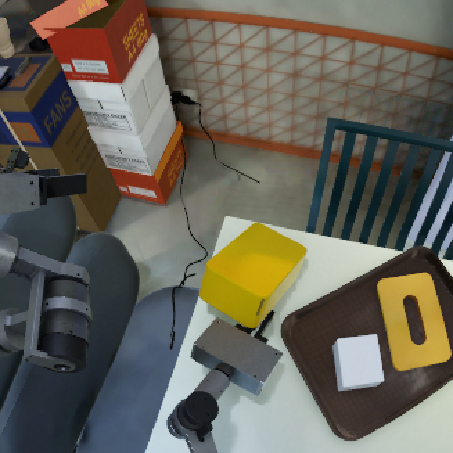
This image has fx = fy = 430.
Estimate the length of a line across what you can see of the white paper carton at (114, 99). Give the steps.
Actual span ≈ 35.3 cm
Edge pixels: (84, 117), (163, 73)
Span in pixels = √((163 − 84)² + (117 − 73)²) = 90 px
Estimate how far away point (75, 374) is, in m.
0.937
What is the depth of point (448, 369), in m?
0.778
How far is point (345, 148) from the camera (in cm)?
116.3
